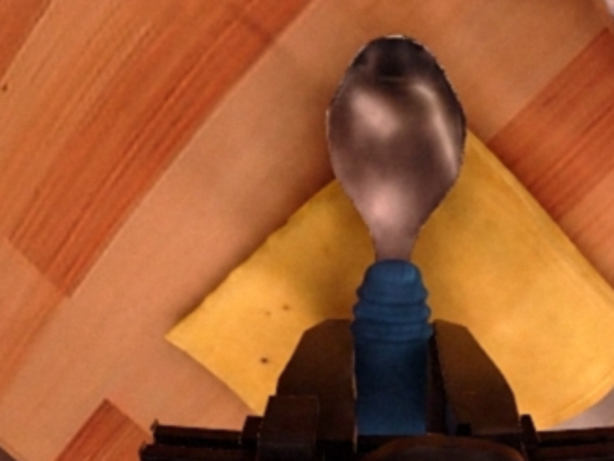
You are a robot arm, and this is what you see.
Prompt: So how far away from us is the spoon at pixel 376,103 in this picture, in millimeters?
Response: Looks like 134mm.

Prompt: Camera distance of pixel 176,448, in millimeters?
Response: Roughly 114mm.

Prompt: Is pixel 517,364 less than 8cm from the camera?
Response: No.

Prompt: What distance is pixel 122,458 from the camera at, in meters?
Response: Looks like 0.208m.

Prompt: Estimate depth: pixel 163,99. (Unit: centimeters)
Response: About 16.2cm.

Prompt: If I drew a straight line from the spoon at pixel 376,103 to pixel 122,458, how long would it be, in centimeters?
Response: My estimate is 16.0cm.

